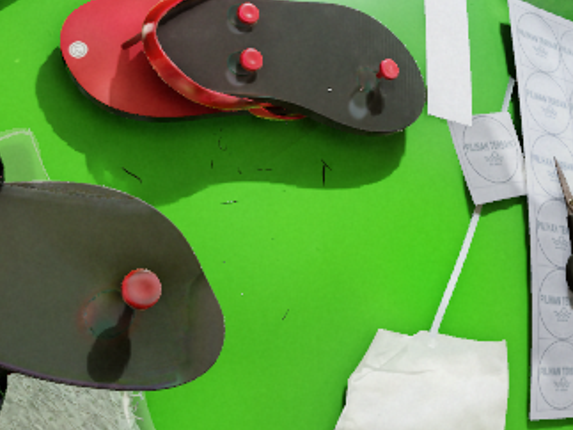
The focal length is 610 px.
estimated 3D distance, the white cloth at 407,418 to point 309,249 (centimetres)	10.9
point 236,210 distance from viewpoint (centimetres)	32.8
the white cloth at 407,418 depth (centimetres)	32.1
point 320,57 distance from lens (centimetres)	33.6
